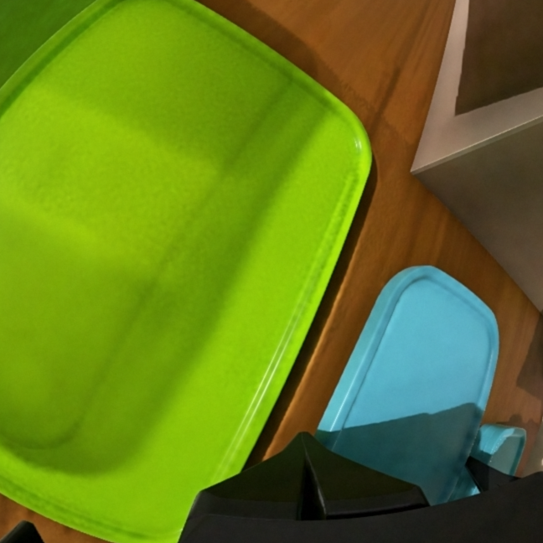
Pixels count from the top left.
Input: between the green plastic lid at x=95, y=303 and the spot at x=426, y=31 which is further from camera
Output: The spot at x=426, y=31
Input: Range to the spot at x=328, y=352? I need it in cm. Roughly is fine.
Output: About 15 centimeters
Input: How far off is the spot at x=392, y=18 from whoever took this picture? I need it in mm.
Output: About 184 millimeters
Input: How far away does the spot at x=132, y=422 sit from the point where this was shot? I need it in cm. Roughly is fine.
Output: About 11 centimeters
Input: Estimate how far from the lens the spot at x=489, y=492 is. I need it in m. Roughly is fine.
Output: About 0.04 meters
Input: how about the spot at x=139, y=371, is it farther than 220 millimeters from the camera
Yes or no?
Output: No
